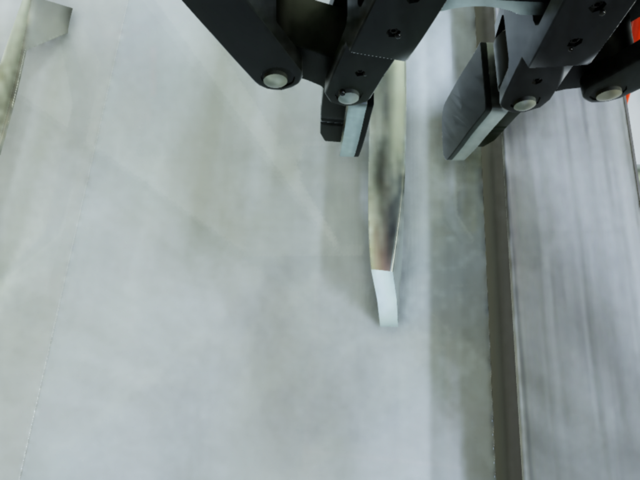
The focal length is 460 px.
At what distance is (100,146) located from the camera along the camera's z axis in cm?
23.9

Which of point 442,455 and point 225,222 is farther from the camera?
point 225,222

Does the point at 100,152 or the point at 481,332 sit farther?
the point at 100,152

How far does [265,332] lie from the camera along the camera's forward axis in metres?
0.19

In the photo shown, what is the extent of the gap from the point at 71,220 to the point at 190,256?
0.07 metres

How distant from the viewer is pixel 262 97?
22.4 cm

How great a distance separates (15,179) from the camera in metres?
0.25

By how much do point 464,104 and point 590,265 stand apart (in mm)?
62

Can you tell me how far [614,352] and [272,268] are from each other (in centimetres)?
12.5

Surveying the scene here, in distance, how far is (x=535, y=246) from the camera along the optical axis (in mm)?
145

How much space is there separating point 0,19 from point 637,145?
3.015ft

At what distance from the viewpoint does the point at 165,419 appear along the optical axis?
0.19m

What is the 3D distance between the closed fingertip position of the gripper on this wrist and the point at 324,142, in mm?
53

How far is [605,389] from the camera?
0.424 ft

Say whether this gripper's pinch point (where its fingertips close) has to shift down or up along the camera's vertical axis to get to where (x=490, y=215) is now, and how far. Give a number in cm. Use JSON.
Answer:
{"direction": "down", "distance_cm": 2.8}

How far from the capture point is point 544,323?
0.14 m

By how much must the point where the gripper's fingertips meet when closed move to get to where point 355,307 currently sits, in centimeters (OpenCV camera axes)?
(-1.5, 6.5, 2.0)

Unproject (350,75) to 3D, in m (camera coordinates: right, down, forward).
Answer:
(0.007, -0.039, 0.108)

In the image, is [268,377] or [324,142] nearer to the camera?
[268,377]

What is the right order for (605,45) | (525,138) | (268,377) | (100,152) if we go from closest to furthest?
(605,45) < (525,138) < (268,377) < (100,152)

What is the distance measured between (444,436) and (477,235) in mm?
75

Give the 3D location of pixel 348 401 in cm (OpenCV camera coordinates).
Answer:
(1.1, 6.1, 17.3)

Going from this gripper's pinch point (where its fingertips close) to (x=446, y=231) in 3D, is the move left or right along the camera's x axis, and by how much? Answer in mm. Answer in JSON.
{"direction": "right", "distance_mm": 22}

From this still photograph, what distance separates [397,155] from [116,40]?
0.19 meters

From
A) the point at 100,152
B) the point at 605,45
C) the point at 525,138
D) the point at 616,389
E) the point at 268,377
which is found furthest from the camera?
the point at 100,152

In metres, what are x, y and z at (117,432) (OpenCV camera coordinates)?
(-0.084, 0.080, 0.190)

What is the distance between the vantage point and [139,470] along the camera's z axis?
0.602 feet
